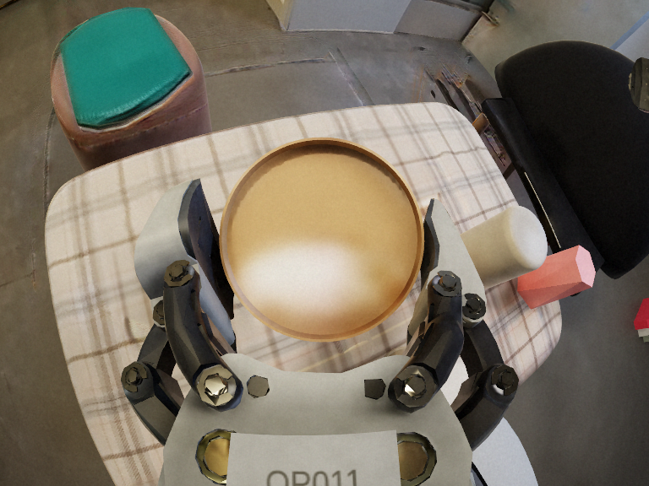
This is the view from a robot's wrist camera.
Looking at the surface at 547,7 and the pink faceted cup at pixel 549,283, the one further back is the surface at 547,7.
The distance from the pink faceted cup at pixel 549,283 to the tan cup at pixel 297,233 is 36cm.
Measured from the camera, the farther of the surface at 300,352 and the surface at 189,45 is the surface at 189,45.
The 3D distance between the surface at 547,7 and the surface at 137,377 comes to 196cm.
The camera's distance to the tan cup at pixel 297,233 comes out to 11cm.
